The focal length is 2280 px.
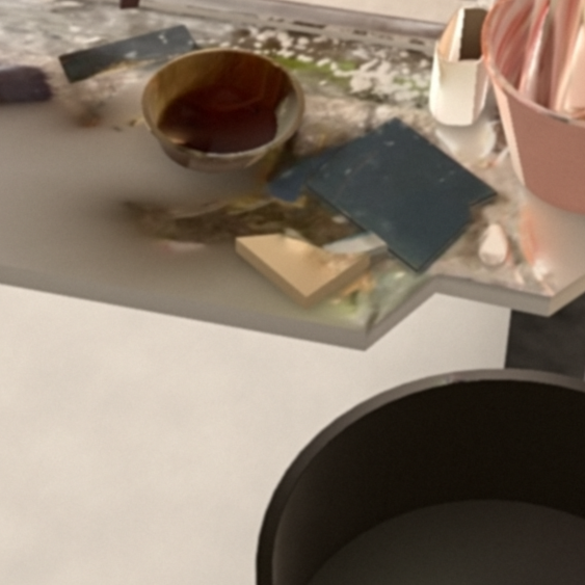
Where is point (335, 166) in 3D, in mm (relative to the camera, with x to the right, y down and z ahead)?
(45, -134, 2433)

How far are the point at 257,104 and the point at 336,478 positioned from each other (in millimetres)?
427

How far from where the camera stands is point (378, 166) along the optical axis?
2434 millimetres

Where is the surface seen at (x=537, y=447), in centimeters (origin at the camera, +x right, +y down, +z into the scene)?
(26.1, 16.5, 242.5)

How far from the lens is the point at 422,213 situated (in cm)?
238.8

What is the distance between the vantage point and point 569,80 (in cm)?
248.6

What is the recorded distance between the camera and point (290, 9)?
2589mm

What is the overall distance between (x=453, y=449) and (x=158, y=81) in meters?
0.51

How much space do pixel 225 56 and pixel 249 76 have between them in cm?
3.4

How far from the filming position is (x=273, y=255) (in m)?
2.33

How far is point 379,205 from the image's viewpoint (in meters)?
2.40

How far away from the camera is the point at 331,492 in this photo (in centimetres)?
236.3

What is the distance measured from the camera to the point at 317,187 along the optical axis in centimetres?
241.2

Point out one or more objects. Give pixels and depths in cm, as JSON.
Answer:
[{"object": "wooden block", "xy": [307, 272], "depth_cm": 230.9}, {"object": "large black container", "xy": [446, 558], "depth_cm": 244.7}, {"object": "pink bucket", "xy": [542, 47], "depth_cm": 245.2}, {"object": "brown round container", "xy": [266, 106], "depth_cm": 248.5}, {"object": "dark blue square", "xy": [391, 158], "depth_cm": 244.3}, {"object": "dark grey rectangular slab", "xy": [99, 57], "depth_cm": 254.7}]
